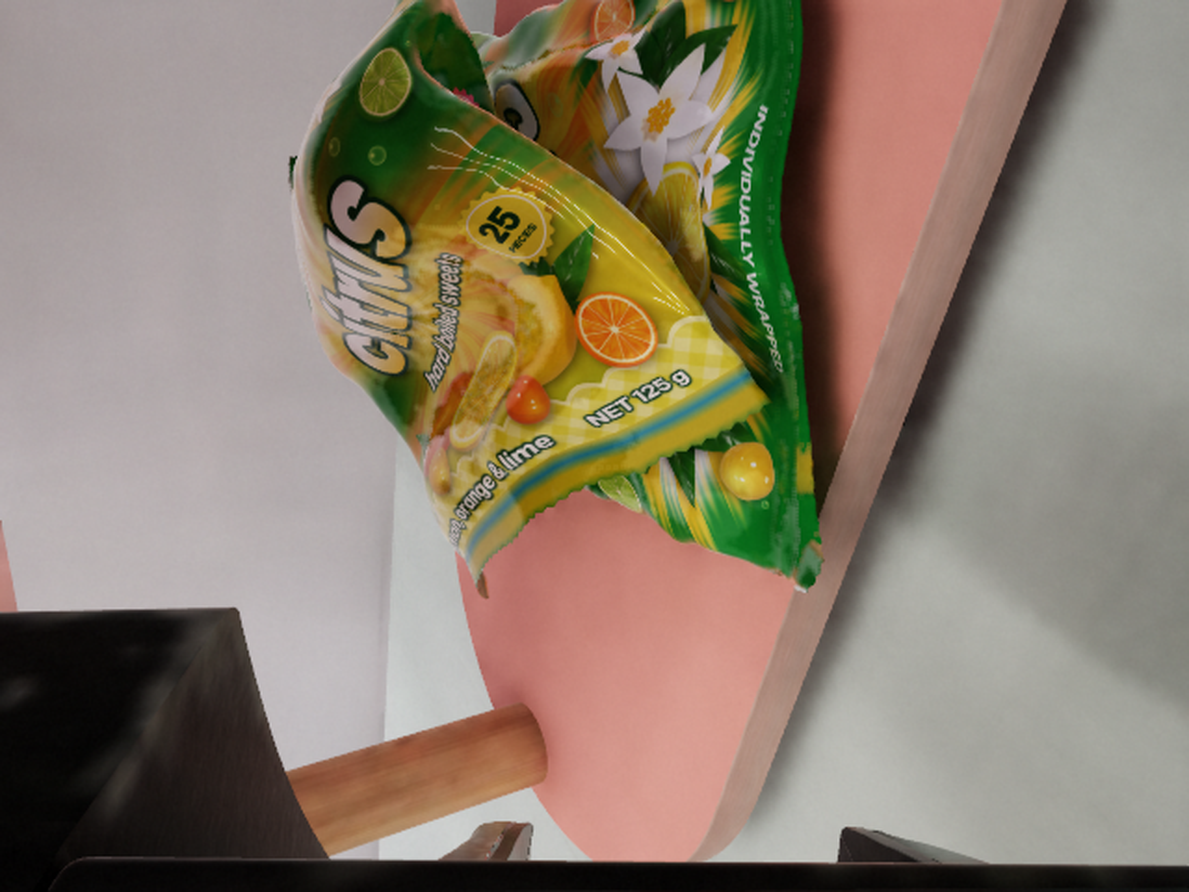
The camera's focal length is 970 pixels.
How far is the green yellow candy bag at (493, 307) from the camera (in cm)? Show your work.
True span ≈ 10.0 cm
Edges: (334, 76), (612, 479)
Span in the image = sqrt((612 - 334)^2 + (479 - 76)^2) = 490 px
Distance from the camera = focal length * true span / span in the image = 970 * 10.0 / 490 = 19.8 cm
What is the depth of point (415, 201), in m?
0.19
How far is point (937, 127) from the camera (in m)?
0.16
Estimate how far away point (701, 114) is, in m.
0.19
